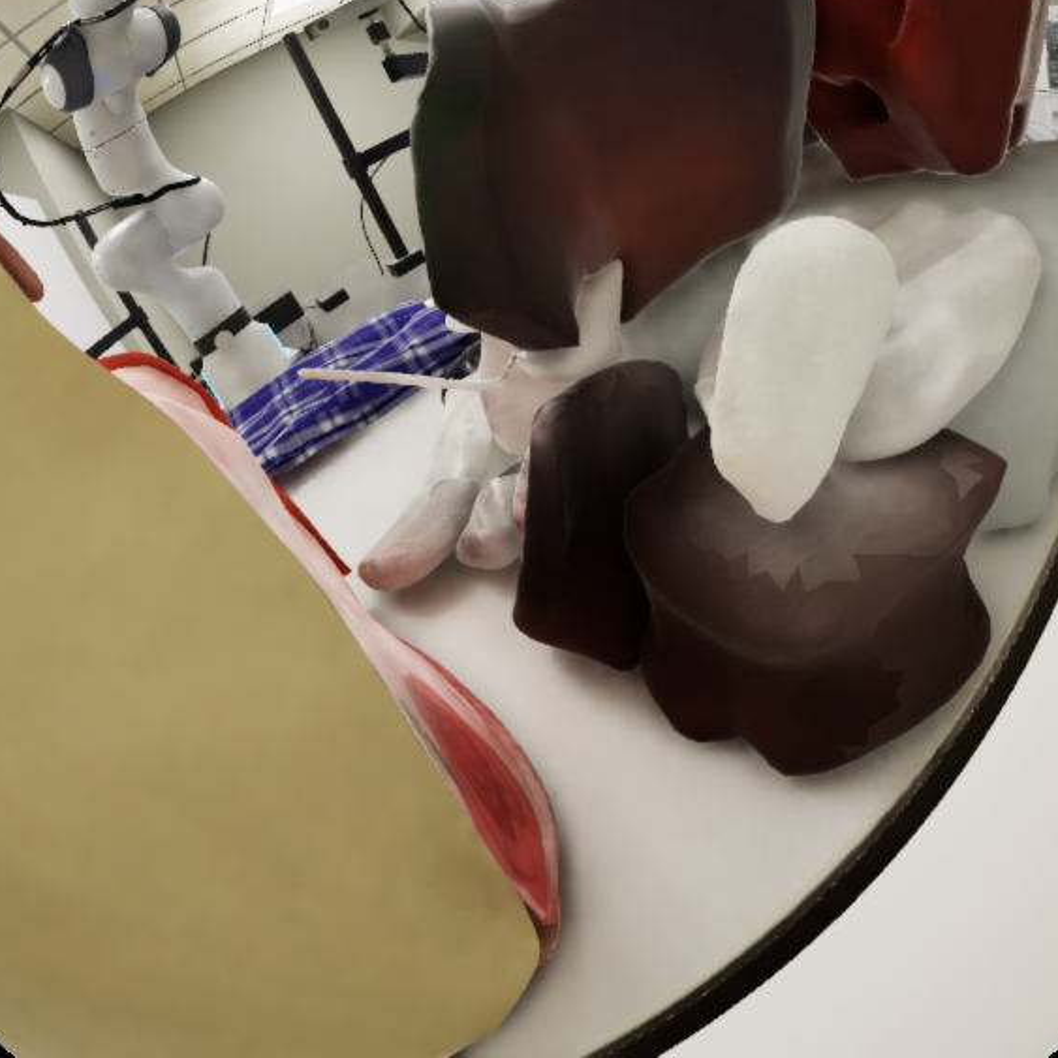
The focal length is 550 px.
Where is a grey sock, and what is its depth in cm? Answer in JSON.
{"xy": [421, 540], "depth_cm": 27.4}
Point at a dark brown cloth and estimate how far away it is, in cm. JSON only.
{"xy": [887, 598], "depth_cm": 10.4}
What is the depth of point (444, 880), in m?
0.121
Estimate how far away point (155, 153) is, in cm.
60.4
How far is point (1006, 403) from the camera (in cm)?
14.2
